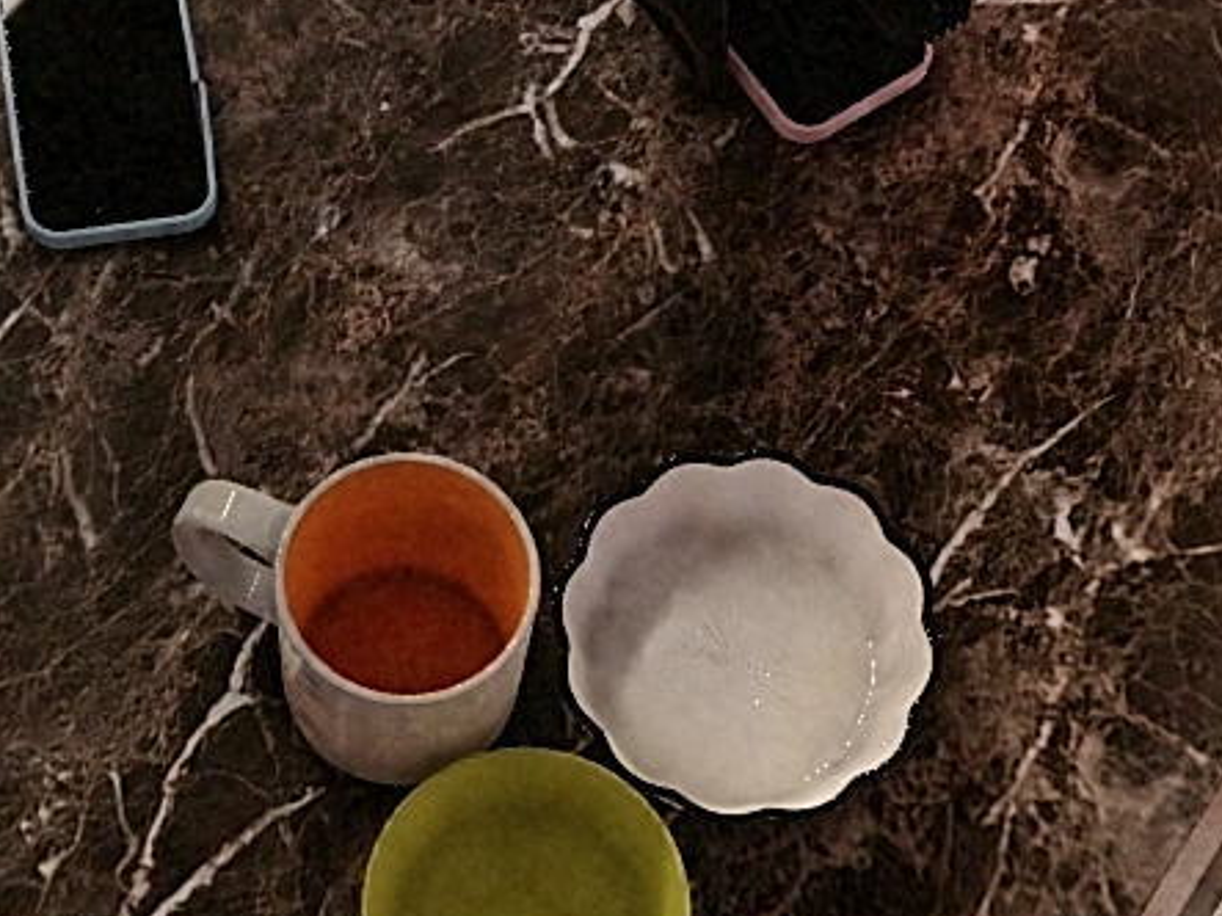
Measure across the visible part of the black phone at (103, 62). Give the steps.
Real size ~ 7.0 cm
Edges: (11, 76), (187, 51)
Apparent size = sqrt((187 - 11)**2 + (76 - 51)**2) = 178 px
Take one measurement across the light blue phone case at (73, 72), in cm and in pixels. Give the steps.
Real size ~ 7.6 cm
Edges: (3, 82), (195, 57)
Apparent size = sqrt((195 - 3)**2 + (82 - 57)**2) = 194 px
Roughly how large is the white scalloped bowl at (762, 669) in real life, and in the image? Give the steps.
Real size ~ 13.6 cm
Edges: (560, 651), (932, 620)
Apparent size = sqrt((932 - 560)**2 + (651 - 620)**2) = 373 px
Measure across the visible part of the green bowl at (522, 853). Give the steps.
Real size ~ 11.3 cm
Edges: (361, 911), (689, 911)
Apparent size = 689 - 361 = 328 px
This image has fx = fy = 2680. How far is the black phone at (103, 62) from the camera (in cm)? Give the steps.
Depth = focal length * real size / apparent size = 2680 * 7.0 / 178 = 105.4 cm
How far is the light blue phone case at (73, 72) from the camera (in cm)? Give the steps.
Depth = focal length * real size / apparent size = 2680 * 7.6 / 194 = 105.0 cm
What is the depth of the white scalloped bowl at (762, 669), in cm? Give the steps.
Depth = focal length * real size / apparent size = 2680 * 13.6 / 373 = 97.7 cm
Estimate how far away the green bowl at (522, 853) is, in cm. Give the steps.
Depth = focal length * real size / apparent size = 2680 * 11.3 / 328 = 92.3 cm
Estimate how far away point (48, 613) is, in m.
0.997
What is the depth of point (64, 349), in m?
1.036
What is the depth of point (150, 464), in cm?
102.0
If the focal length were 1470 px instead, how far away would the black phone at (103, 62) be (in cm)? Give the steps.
Depth = focal length * real size / apparent size = 1470 * 7.0 / 178 = 57.8 cm
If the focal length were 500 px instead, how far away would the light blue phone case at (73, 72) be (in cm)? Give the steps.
Depth = focal length * real size / apparent size = 500 * 7.6 / 194 = 19.6 cm
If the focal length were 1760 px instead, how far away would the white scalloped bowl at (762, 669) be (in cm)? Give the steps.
Depth = focal length * real size / apparent size = 1760 * 13.6 / 373 = 64.2 cm
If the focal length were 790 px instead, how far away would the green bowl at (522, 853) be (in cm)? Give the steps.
Depth = focal length * real size / apparent size = 790 * 11.3 / 328 = 27.2 cm
